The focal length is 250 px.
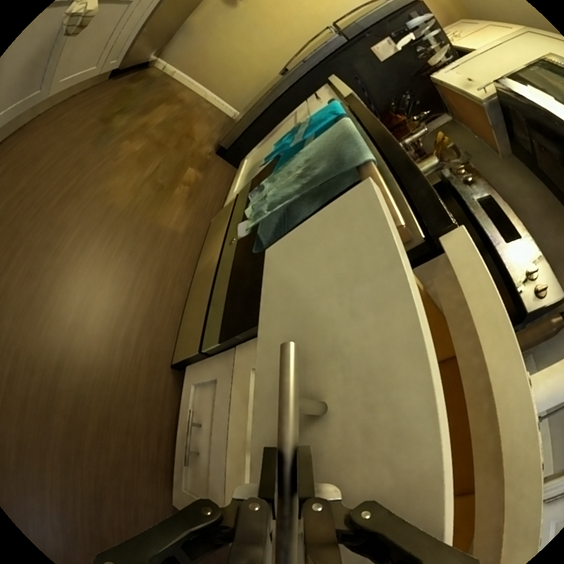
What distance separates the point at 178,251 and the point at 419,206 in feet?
3.192

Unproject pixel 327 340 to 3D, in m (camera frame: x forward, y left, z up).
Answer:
(0.173, -0.032, -0.041)

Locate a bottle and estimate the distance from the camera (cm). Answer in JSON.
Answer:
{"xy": [558, 323], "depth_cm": 38.8}

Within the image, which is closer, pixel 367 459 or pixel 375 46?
pixel 367 459

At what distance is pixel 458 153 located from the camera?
888 mm

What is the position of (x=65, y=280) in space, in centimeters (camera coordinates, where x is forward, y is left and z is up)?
(63.4, 73.0, 0.5)

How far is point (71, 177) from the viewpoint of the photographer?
2.444 feet

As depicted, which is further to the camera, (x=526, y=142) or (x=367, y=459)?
(x=526, y=142)

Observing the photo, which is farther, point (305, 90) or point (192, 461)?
point (305, 90)

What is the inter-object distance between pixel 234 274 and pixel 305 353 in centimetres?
54.0

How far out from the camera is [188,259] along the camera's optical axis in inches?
41.71

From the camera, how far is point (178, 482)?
0.500 metres

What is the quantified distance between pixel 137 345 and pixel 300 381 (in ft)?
2.569

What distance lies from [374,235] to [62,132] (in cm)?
143.2

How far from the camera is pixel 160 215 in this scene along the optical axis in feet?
3.407

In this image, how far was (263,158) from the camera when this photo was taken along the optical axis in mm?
1152

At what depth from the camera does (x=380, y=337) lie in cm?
14.2

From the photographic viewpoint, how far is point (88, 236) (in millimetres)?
750
